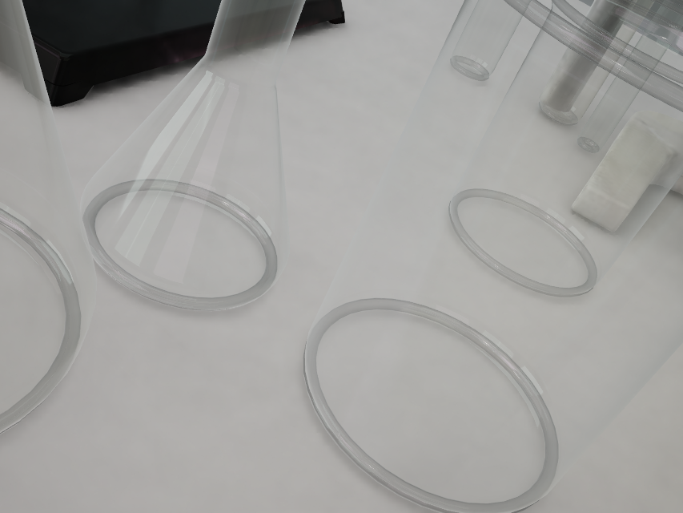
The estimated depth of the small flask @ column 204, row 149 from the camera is 16.4 centimeters.
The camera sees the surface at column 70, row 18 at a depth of 24.2 centimeters.
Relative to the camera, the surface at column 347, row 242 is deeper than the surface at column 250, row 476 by 7.7 centimeters.
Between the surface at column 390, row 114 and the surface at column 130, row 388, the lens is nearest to the surface at column 130, row 388.
